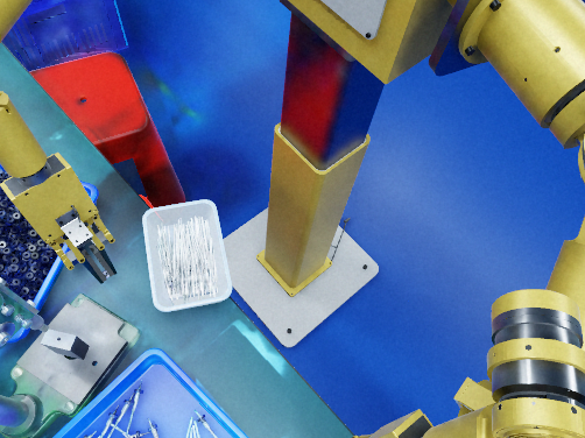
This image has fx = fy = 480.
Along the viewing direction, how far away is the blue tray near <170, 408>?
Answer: 758 mm
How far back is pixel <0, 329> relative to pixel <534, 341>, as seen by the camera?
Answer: 159 mm
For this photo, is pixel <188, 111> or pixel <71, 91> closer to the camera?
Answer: pixel <71, 91>
